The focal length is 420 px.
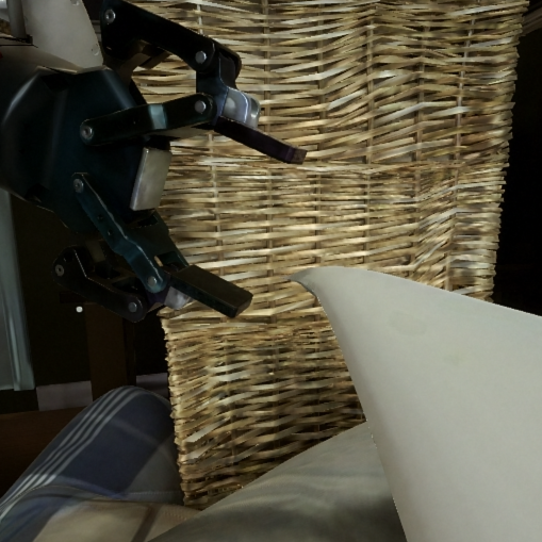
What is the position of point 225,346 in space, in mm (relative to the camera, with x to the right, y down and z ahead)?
(-42, 70, 391)

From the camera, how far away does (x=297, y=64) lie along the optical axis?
376mm

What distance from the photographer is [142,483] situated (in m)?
0.442

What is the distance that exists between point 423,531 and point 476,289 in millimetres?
396

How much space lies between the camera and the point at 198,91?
17.9cm

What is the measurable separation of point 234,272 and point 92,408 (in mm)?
264

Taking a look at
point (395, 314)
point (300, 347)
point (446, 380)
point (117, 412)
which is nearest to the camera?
point (446, 380)

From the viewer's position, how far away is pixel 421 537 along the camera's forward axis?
0.061 m

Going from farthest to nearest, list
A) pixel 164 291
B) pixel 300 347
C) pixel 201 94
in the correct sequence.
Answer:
pixel 300 347
pixel 164 291
pixel 201 94

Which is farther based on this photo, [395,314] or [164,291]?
[164,291]

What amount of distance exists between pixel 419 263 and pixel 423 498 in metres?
0.371

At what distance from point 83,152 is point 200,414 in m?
0.273

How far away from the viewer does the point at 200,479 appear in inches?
16.11

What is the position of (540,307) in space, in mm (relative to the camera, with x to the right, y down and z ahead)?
(550, 74, 837)

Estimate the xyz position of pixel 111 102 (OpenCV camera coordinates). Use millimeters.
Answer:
(-73, -77, 193)

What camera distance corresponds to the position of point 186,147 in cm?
37.3

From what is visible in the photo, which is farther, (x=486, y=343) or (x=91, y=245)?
(x=91, y=245)

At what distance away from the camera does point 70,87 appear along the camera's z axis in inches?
7.82

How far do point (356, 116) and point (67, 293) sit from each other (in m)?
0.517

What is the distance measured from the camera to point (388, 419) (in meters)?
0.082

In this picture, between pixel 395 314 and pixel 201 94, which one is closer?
pixel 395 314

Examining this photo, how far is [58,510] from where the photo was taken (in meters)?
0.355

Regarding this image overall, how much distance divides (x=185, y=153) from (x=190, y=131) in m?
0.170
